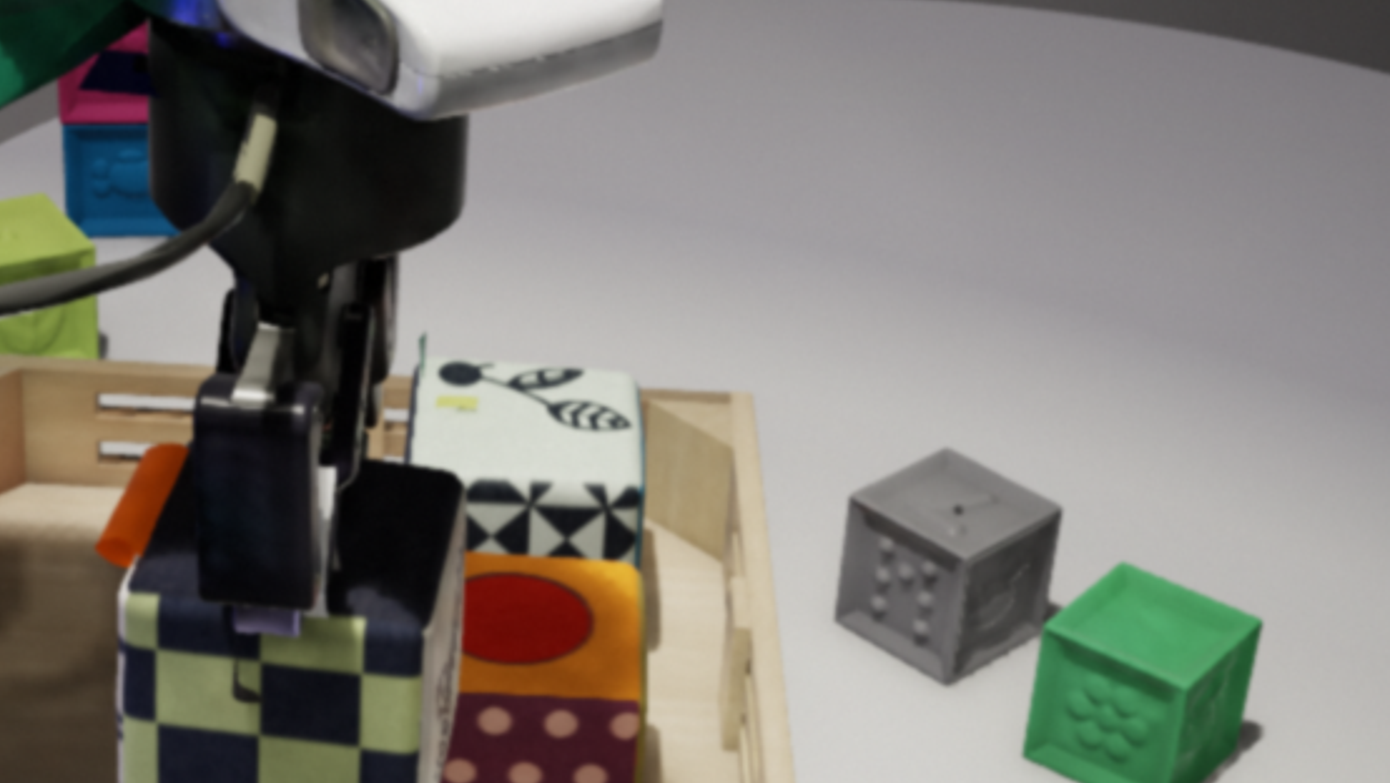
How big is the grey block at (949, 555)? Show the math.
True size ≈ 7.4 cm
Edges: (897, 657), (993, 472)
Size in pixels = sqrt((993 - 897)^2 + (657 - 472)^2) = 208 px
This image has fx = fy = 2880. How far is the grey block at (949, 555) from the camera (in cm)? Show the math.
Depth = focal length * true size / size in pixels = 2880 * 7.4 / 208 = 102.5 cm
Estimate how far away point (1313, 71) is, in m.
1.517
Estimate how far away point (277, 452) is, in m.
0.639
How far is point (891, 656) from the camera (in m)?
1.013
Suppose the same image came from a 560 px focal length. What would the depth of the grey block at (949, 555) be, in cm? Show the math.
Depth = focal length * true size / size in pixels = 560 * 7.4 / 208 = 19.9 cm
